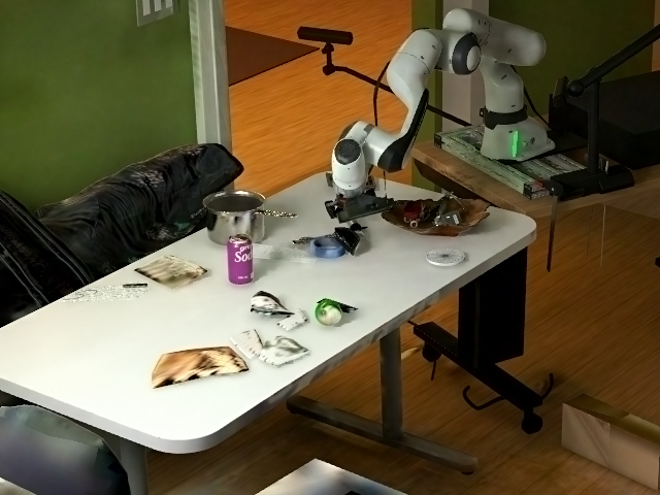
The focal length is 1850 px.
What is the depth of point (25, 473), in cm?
350.6
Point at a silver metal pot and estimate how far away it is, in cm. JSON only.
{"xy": [240, 212], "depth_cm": 495.4}
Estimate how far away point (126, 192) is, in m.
5.473
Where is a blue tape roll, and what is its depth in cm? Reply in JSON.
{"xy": [338, 252], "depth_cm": 492.0}
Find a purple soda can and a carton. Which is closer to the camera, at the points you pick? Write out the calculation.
Purple soda can: pixel (241, 242), depth ~ 472.9 cm
Carton: pixel (628, 451), depth ~ 525.4 cm
Compare the depths: 472.9 < 525.4
Answer: purple soda can
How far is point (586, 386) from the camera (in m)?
5.803
